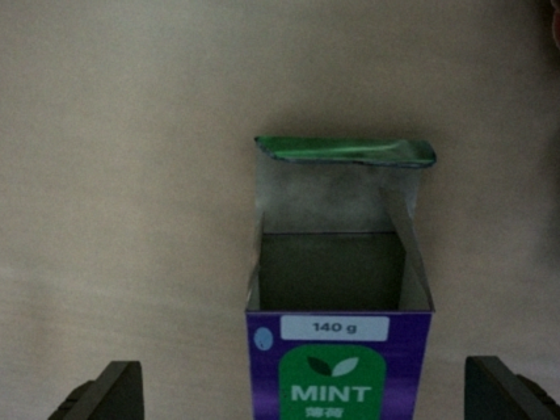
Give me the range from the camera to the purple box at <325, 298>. Estimated at 209 mm.
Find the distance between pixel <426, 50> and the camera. Pixel <426, 50> sits about 156 mm away.
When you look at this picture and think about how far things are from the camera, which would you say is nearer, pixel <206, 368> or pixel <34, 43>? It looks like pixel <34, 43> is nearer.
